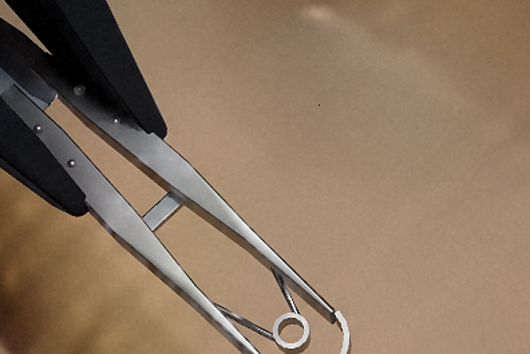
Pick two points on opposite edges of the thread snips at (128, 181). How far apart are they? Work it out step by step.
Actual size: about 1.7 cm
Edge pixels: (93, 217), (167, 142)
Size in pixels = sqrt((167 - 93)^2 + (217 - 142)^2) = 105 px
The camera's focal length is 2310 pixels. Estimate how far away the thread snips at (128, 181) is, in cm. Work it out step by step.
Depth = focal length * actual size / size in pixels = 2310 * 1.7 / 105 = 37.4 cm
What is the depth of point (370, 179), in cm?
46.5
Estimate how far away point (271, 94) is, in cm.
47.0
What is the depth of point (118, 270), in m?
0.460
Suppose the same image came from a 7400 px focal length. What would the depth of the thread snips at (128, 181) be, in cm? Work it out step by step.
Depth = focal length * actual size / size in pixels = 7400 * 1.7 / 105 = 119.8 cm
